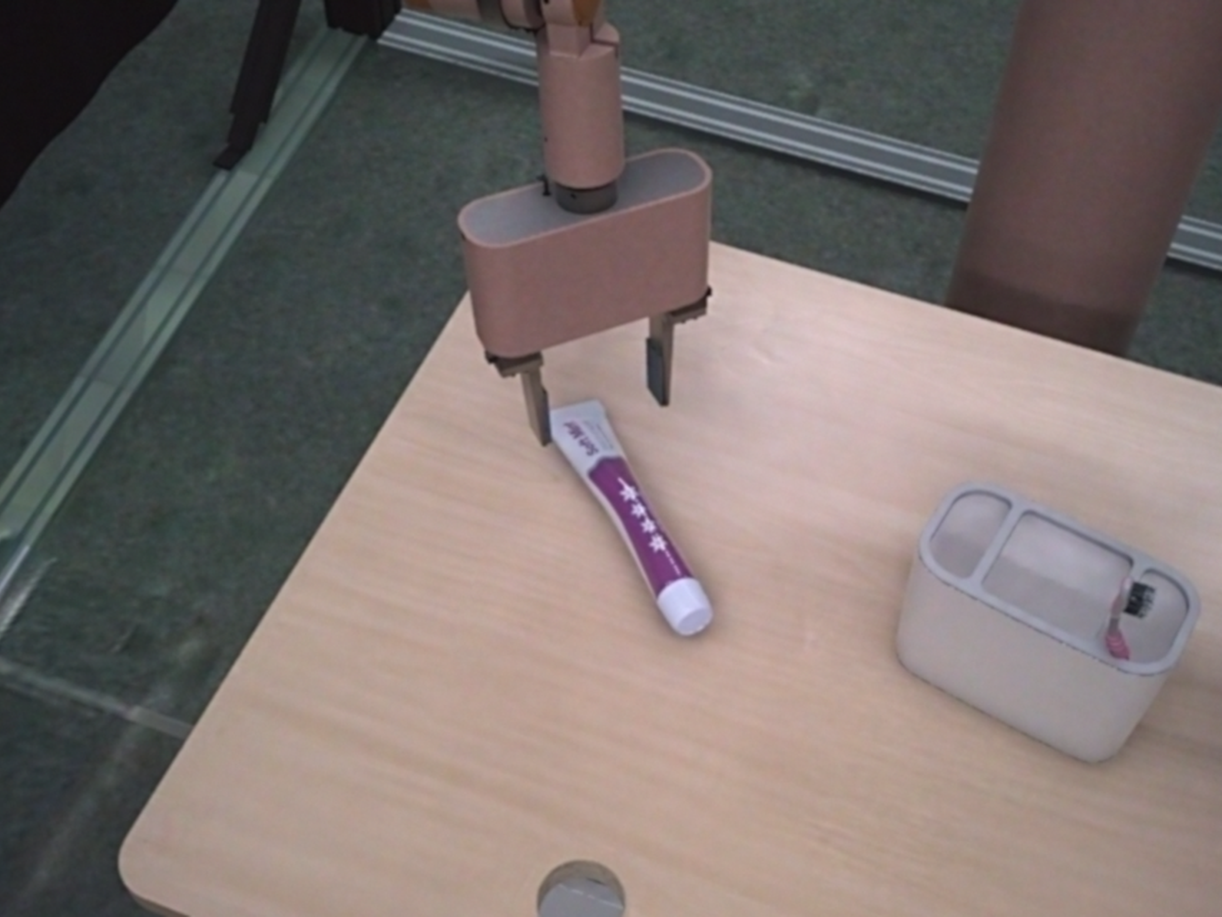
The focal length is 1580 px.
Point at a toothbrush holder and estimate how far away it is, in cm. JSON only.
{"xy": [996, 619], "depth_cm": 87.7}
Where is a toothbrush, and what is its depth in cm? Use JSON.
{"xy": [1113, 645], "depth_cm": 84.3}
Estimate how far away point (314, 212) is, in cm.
204.1
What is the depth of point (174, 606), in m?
1.666
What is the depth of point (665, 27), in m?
2.310
